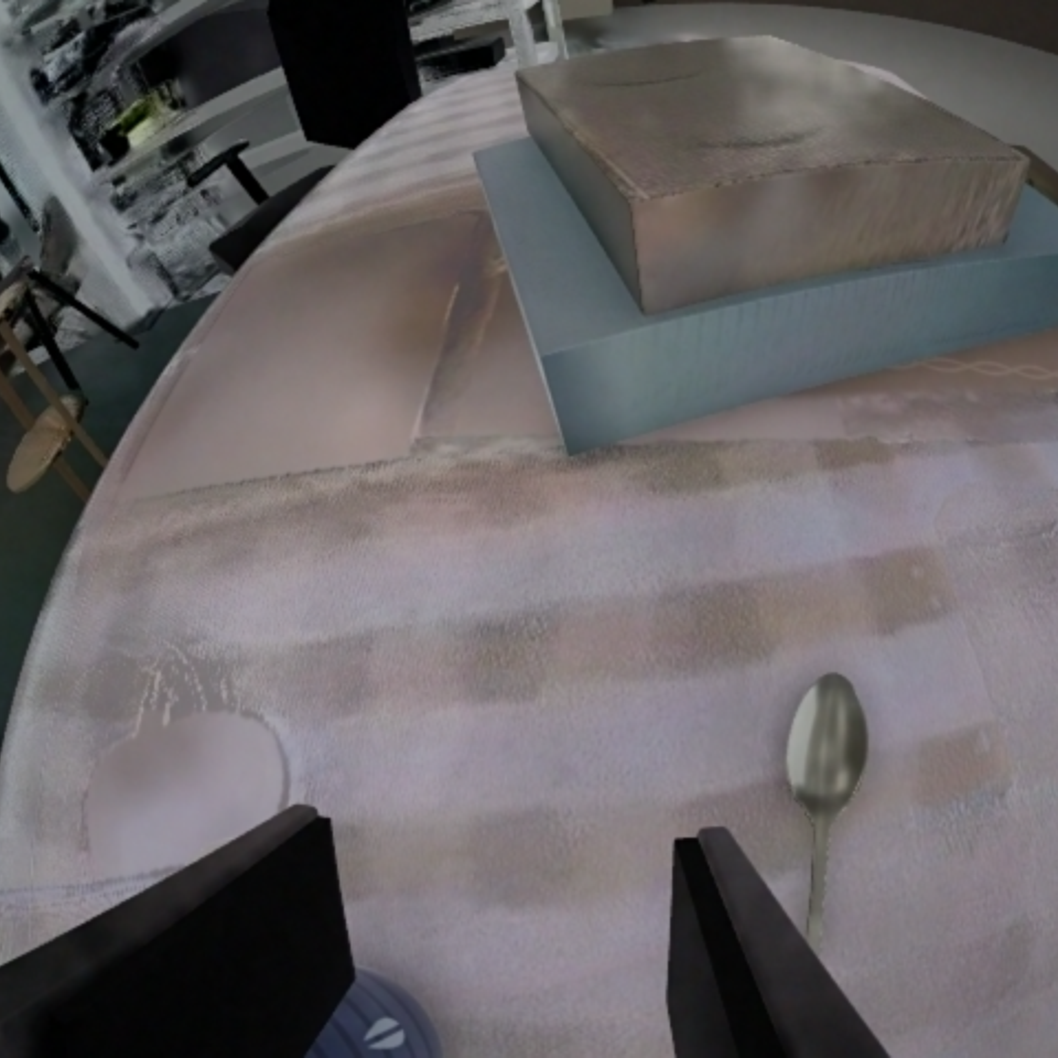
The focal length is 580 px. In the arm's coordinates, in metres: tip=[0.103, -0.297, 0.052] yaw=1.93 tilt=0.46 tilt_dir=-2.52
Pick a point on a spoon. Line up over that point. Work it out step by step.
Spoon: pixel (823, 717)
Where the gripper would land: (604, 882)
Offset right in the picture ≈ 0.070 m
Offset up in the picture ≈ 0.048 m
Picture right, in the arm's axes = (cos(yaw), sin(yaw)) = (cos(1.93), sin(1.93)) = (-0.352, 0.936)
Picture up, in the arm's axes = (-sin(yaw), cos(yaw)) = (-0.936, -0.352)
Move = offset right × picture right + offset up × picture up = 0.070 × (-0.352, 0.936) + 0.048 × (-0.936, -0.352) = (-0.070, 0.049) m
Goal = tip + move = (0.103, -0.297) + (-0.070, 0.049) = (0.033, -0.248) m
Distance to move = √((-0.070)² + 0.049²) = 0.085 m
Lined up already (within 0.02 m)? 0.085 ≥ 0.02, so no
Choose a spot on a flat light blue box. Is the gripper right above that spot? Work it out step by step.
Flat light blue box: pixel (1045, 252)
Where the gripper would land: (604, 882)
Offset right in the picture ≈ 0.228 m
Offset up in the picture ≈ 0.236 m
Picture right, in the arm's axes = (cos(yaw), sin(yaw)) = (cos(1.93), sin(1.93)) = (-0.352, 0.936)
Picture up, in the arm's axes = (-sin(yaw), cos(yaw)) = (-0.936, -0.352)
Move = offset right × picture right + offset up × picture up = 0.228 × (-0.352, 0.936) + 0.236 × (-0.936, -0.352) = (-0.301, 0.130) m
Goal = tip + move = (0.103, -0.297) + (-0.301, 0.130) = (-0.198, -0.167) m
Distance to move = √((-0.301)² + 0.130²) = 0.328 m
Lined up (within 0.02 m)? 0.328 ≥ 0.02, so no
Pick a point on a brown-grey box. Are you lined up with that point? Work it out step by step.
Brown-grey box: pixel (635, 146)
Where the gripper would land: (604, 882)
Offset right in the picture ≈ 0.025 m
Offset up in the picture ≈ 0.230 m
Picture right, in the arm's axes = (cos(yaw), sin(yaw)) = (cos(1.93), sin(1.93)) = (-0.352, 0.936)
Picture up, in the arm's axes = (-sin(yaw), cos(yaw)) = (-0.936, -0.352)
Move = offset right × picture right + offset up × picture up = 0.025 × (-0.352, 0.936) + 0.230 × (-0.936, -0.352) = (-0.224, -0.058) m
Goal = tip + move = (0.103, -0.297) + (-0.224, -0.058) = (-0.121, -0.355) m
Distance to move = √((-0.224)² + (-0.058)²) = 0.231 m
Lined up (within 0.02 m)? 0.231 ≥ 0.02, so no
